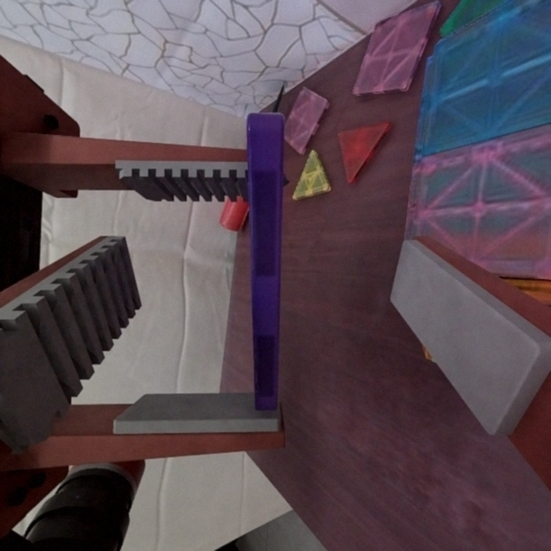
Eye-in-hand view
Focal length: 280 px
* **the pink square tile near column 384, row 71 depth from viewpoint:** 0.306 m.
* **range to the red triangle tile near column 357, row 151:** 0.327 m.
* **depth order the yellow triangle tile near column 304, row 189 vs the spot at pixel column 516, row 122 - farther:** The yellow triangle tile near column 304, row 189.
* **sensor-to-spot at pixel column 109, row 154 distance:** 0.071 m.
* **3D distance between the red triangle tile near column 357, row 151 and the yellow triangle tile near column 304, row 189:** 0.093 m.
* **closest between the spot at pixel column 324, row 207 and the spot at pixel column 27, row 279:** The spot at pixel column 27, row 279.
